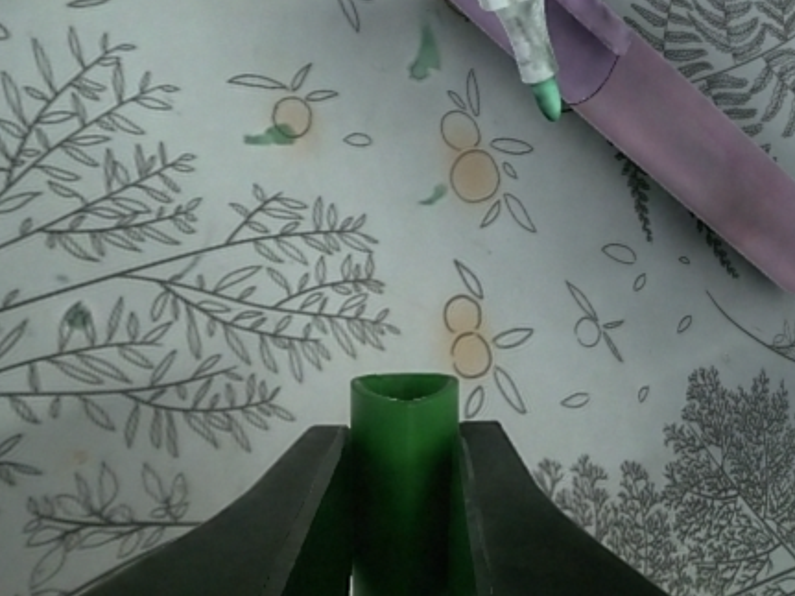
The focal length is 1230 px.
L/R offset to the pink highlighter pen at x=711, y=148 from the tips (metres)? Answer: Looks like 0.064 metres right.
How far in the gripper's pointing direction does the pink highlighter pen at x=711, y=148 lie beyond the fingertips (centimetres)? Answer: 13.1 centimetres or so.
